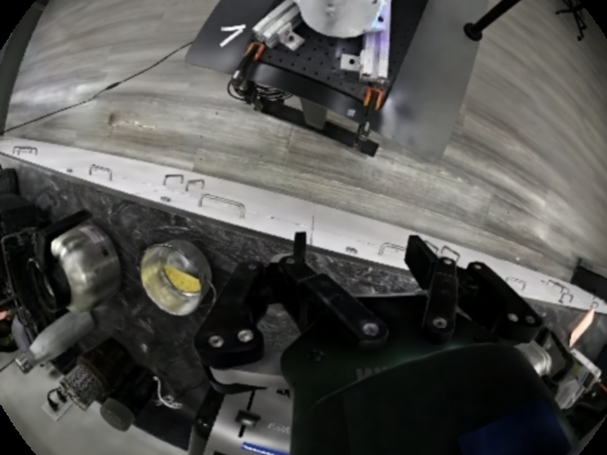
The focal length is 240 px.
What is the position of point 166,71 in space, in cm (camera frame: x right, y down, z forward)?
(-82.5, -93.5, 109.4)

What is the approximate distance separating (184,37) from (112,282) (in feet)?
4.825

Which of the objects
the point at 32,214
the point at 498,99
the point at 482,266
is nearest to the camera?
the point at 482,266

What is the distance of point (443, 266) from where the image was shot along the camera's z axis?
112mm

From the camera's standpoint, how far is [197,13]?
1001mm

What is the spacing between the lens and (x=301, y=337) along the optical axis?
77 millimetres

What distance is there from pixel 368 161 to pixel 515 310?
3.823 ft

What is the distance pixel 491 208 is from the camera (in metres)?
1.155

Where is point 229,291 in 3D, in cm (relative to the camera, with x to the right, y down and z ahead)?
(-3.0, 2.6, 9.5)

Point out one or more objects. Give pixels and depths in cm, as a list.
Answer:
- silver coffee pot (88,265): 30.5 cm
- dark coffee grinder (115,406): 31.2 cm

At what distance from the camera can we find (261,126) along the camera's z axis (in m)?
1.148

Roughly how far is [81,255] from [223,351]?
1.407ft

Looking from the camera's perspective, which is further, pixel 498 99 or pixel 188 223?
pixel 498 99

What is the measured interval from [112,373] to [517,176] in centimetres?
204.3

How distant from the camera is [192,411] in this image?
18.94 inches

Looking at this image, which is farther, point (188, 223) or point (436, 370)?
point (188, 223)

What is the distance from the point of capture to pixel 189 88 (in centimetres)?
111.5

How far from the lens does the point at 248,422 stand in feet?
0.858
